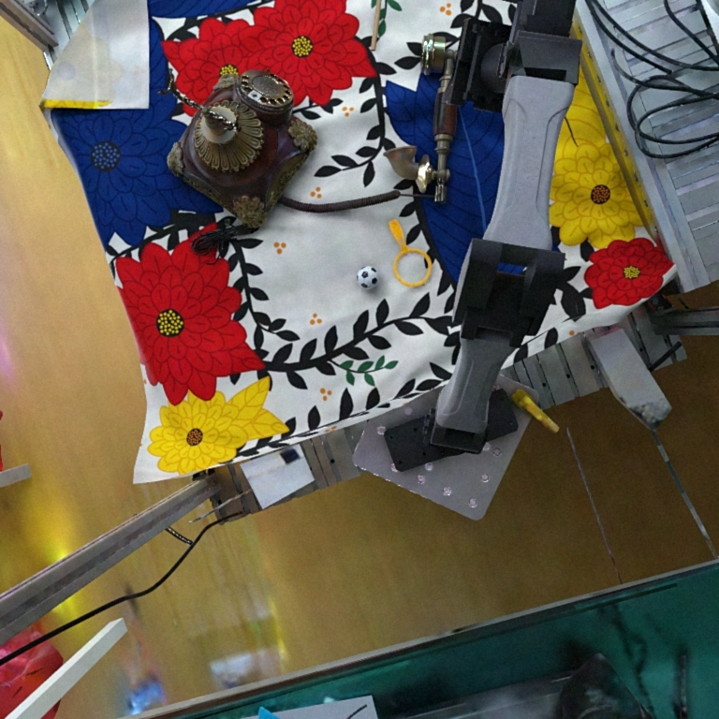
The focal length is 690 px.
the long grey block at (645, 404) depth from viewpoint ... 105 centimetres
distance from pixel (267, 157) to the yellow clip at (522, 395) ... 53 centimetres
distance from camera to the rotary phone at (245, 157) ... 100 centimetres
